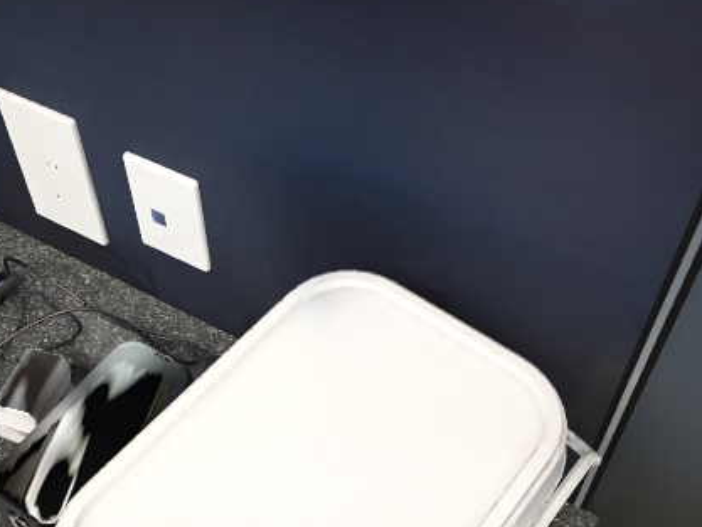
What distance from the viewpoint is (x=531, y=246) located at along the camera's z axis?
0.55 meters

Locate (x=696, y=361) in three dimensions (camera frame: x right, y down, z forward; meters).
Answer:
(0.204, 0.058, 0.549)

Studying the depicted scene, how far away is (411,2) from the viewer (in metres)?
0.47

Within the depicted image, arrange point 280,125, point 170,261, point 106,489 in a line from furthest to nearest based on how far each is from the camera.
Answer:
1. point 170,261
2. point 280,125
3. point 106,489

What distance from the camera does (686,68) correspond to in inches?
16.71

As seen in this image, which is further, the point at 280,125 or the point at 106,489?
the point at 280,125

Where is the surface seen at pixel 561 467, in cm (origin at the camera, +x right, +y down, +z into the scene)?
(11.3, 11.0, 49.5)

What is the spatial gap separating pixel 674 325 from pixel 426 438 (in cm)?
16.9

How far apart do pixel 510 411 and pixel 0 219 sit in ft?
2.05

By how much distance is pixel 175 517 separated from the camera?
1.461ft

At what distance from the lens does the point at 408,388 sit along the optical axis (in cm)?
49.8

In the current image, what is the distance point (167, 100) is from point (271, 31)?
0.13 meters

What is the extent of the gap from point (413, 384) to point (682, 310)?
162 mm

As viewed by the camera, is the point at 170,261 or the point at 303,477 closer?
the point at 303,477

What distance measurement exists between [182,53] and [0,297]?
1.204 ft

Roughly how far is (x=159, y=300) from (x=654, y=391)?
1.508 ft

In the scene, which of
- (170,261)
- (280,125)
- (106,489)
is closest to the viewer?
(106,489)

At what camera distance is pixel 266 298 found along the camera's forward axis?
0.75 m

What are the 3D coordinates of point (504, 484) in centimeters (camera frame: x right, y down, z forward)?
(7.7, 11.2, 46.2)

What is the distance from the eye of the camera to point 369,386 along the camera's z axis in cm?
49.9

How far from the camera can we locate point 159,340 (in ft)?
2.68

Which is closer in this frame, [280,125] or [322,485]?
[322,485]

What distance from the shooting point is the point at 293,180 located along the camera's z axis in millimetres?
625
